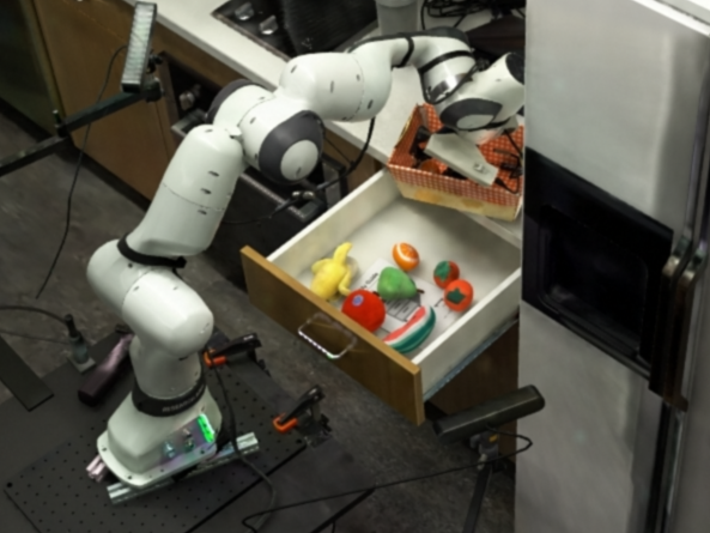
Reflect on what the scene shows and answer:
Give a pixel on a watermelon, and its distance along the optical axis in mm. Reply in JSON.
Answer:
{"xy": [425, 320], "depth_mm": 2852}

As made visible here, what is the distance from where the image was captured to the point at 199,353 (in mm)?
2859

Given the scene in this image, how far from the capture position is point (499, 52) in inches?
119.41

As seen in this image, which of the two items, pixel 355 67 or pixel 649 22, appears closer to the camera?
pixel 649 22

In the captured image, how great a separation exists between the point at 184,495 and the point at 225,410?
190 mm

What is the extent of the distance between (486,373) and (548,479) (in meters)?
0.392

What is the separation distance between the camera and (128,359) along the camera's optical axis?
9.332ft

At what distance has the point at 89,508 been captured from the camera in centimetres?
264.2

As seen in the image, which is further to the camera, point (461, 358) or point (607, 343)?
point (461, 358)

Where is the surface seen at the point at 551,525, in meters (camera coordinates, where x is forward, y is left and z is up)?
(3.037, -0.387, -0.510)

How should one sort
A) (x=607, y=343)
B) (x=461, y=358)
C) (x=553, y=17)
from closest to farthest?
(x=553, y=17)
(x=607, y=343)
(x=461, y=358)

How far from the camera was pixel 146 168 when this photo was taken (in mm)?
3962

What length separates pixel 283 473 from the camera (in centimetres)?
267.9

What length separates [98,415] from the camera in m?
2.794

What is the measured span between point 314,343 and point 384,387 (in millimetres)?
156

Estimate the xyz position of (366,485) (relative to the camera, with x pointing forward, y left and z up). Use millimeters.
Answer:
(2650, -21, -378)

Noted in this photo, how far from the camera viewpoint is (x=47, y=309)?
3985 millimetres

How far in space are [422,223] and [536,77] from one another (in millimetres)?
863
